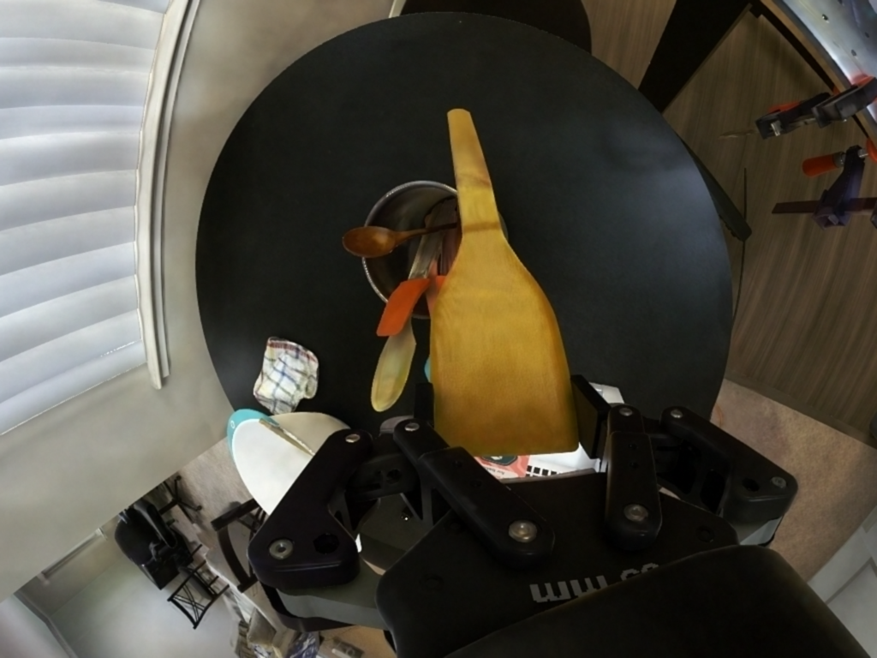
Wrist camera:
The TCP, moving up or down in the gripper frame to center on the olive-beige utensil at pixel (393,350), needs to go 0.042 m down.
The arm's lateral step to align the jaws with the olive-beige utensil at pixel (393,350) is 0.064 m left.
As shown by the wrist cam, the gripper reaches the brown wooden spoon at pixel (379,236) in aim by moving up.
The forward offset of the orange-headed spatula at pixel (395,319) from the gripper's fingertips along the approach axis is 0.193 m.
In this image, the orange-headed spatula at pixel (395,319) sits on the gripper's left.
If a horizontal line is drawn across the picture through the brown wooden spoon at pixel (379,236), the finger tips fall below it.
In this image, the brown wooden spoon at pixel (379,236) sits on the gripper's left.
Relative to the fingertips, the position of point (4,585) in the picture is lower.
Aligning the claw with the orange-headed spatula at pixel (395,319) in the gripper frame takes 0.062 m left and 0.011 m down.
